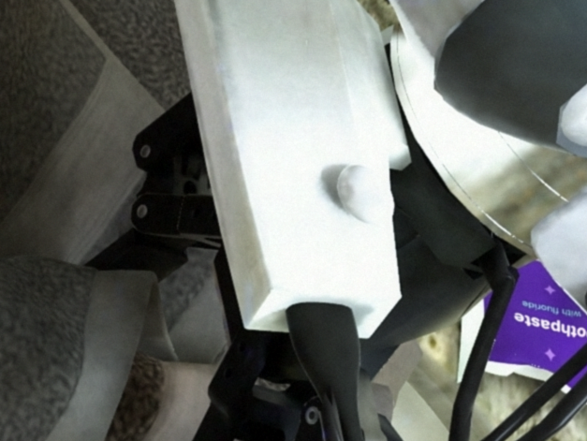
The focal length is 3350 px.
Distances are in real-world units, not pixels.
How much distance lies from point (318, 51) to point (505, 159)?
5.7 cm

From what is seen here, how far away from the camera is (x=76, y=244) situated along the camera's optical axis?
1071 mm

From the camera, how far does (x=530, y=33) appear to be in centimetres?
76.3

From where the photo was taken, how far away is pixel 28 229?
3.469 ft

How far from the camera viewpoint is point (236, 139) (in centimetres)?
85.3

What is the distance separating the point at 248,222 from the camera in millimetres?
842

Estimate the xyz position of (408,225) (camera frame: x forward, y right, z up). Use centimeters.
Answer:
(91.2, 3.1, -0.1)

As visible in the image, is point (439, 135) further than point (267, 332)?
No

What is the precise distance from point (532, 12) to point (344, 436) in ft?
0.42

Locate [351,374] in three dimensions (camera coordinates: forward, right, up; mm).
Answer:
(832, 14, -38)

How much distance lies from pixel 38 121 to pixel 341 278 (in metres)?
0.25

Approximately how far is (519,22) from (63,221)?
13.09 inches

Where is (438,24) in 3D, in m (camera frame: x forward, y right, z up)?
(0.775, 0.034, 0.045)

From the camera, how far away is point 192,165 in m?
1.02

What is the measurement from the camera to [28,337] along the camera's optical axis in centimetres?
95.7

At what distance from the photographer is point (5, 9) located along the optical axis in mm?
1050

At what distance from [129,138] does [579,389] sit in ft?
0.91

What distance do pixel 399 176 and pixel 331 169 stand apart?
0.163 ft

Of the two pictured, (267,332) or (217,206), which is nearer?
(217,206)

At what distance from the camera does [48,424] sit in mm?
958
